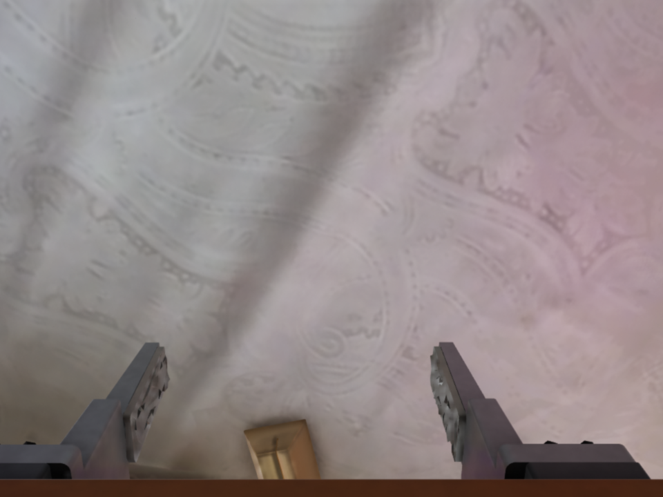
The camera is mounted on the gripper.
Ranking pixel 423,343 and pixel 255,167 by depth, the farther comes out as pixel 423,343.
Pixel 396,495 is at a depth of 0.115 metres.
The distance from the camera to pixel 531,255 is 0.284 metres.
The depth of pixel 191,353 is 0.303 metres.
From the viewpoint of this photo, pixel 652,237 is 0.280 metres away.
